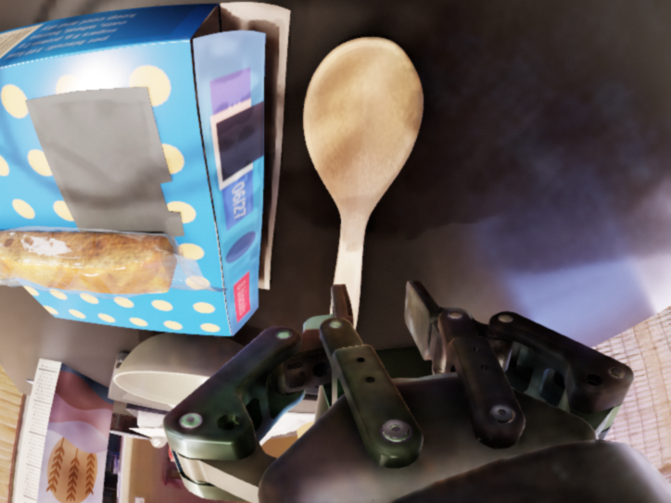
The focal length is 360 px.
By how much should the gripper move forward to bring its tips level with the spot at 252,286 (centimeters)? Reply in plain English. The remaining forward travel before the fingers are even with the spot at 252,286 is 4.5 cm.
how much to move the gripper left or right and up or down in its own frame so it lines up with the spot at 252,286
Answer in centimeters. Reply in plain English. In gripper coordinates, pointing the fingers straight at the spot at 252,286 calls for a shift of 6.6 cm left and 1.3 cm down.
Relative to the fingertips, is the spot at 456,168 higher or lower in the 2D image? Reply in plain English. In the 2D image, the spot at 456,168 appears higher than the fingertips.
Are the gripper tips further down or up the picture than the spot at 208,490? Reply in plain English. The gripper tips are further up in the picture.
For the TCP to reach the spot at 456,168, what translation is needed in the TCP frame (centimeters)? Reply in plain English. I can touch the spot at 456,168 with my fingertips by moving 4.5 cm right, 6.1 cm up and 2.3 cm forward.
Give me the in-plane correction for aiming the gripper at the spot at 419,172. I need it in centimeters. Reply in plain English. Aiming the tool tip at the spot at 419,172 without moving forward requires 2.5 cm right and 5.8 cm up.
